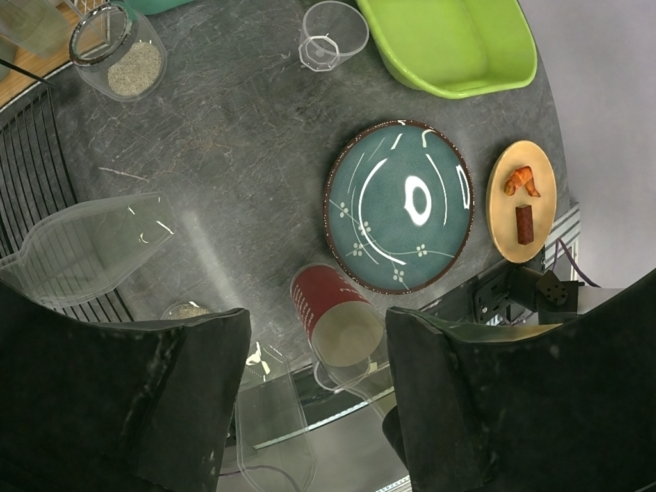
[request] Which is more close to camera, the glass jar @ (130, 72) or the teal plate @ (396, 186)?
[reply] glass jar
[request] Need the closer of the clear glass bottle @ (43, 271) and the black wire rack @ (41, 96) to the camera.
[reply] clear glass bottle
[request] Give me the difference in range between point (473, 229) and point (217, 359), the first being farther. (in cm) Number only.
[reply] 31
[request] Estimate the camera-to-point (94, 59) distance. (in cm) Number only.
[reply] 14
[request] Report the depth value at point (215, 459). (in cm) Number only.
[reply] 6
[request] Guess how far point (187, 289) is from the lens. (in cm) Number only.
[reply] 30
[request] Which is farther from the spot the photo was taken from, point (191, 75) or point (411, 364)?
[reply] point (191, 75)
